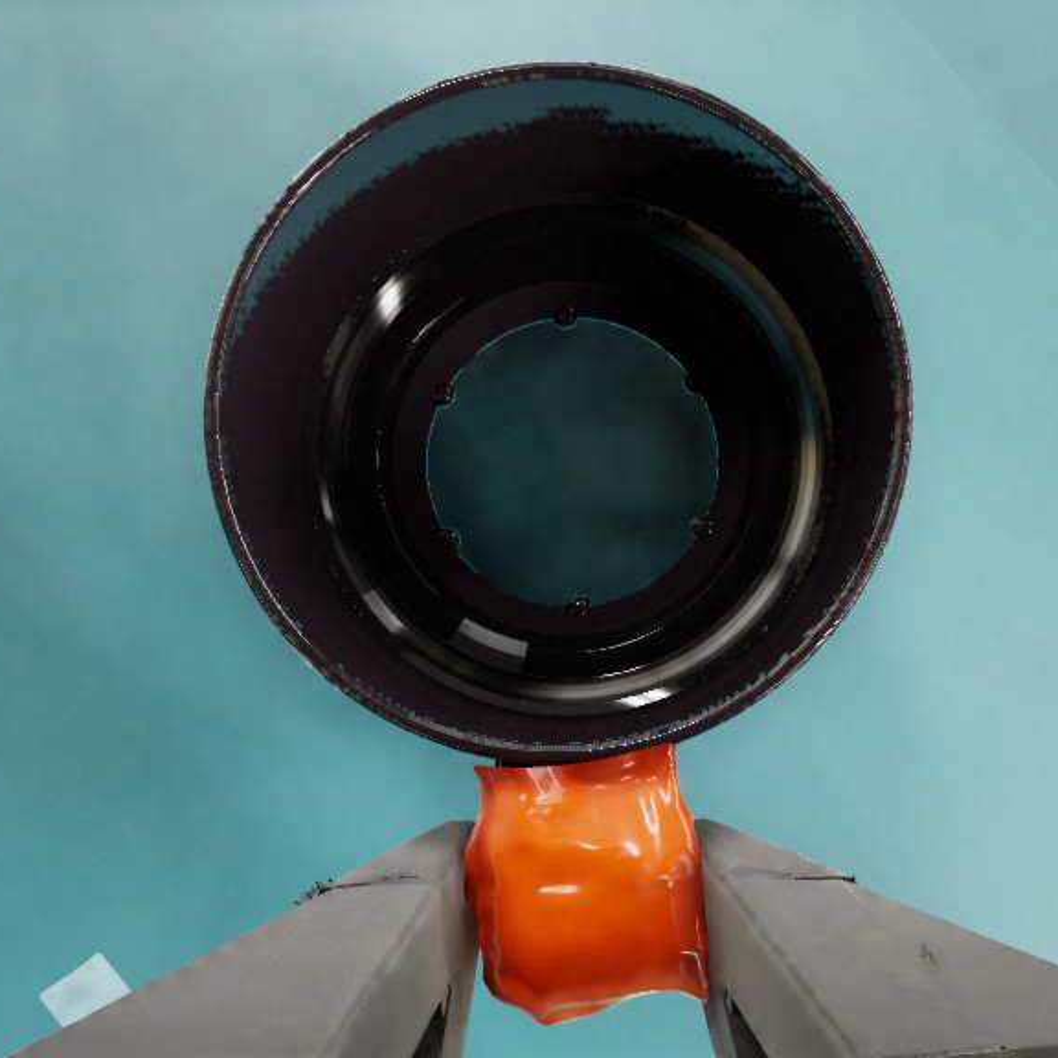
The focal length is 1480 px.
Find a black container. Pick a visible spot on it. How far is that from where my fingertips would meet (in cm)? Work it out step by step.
Where the fingertips would meet: at (582, 842), depth ≈ 16.4 cm
Black container: at (667, 212), depth ≈ 18.9 cm
Forward = object depth - fingertip depth = 18.9 - 16.4 = 2.5 cm
Right of the fingertips ≈ 1.1 cm
Down from the fingertips ≈ -7.5 cm
Total distance = √(forward² + right² + down²) = √(2.5² + 1.1² + (-7.5)²) = 8.0 cm
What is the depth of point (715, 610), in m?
0.187
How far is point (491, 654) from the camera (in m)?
0.188
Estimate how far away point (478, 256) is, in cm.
19.2
